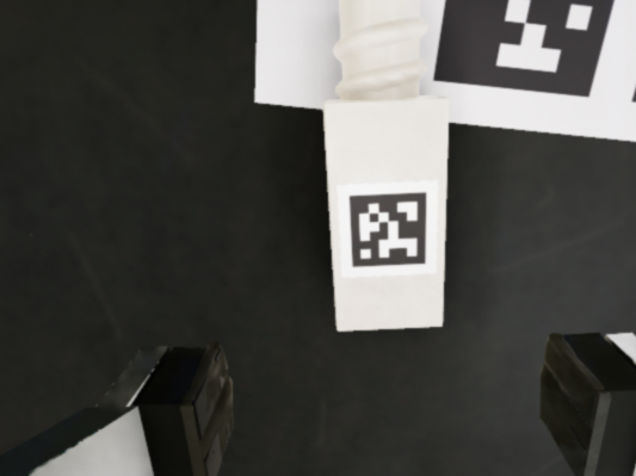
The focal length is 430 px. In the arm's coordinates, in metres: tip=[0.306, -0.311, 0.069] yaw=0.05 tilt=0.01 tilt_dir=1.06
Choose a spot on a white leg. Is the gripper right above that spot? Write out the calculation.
White leg: at (383, 279)
Spot straight below the gripper: (372, 288)
Gap right in the image ≈ 0.003 m
Gap up in the image ≈ 0.002 m
Image right, in the arm's axes = (cos(yaw), sin(yaw)) = (cos(0.05), sin(0.05)) = (0.999, 0.050)
Image up, in the arm's axes = (-sin(yaw), cos(yaw)) = (-0.050, 0.999)
Move = gap right × image right + gap up × image up = 0.003 × (0.999, 0.050) + 0.002 × (-0.050, 0.999) = (0.003, 0.002) m
Goal = tip + move = (0.306, -0.311) + (0.003, 0.002) = (0.309, -0.309) m
Distance to move = √(0.003² + 0.002²) = 0.004 m
Lined up (within 0.02 m)? 0.004 < 0.02, so yes
